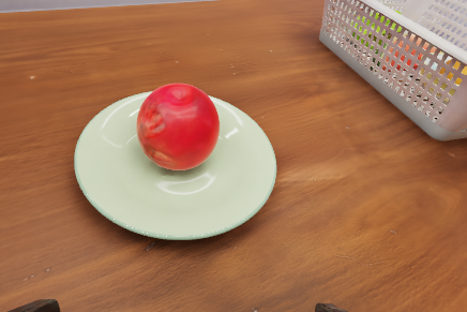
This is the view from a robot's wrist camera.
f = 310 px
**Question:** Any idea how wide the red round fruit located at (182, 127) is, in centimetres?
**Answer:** Close to 7.2 cm.

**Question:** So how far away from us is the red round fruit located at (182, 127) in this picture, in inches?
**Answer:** Roughly 9.6 in.

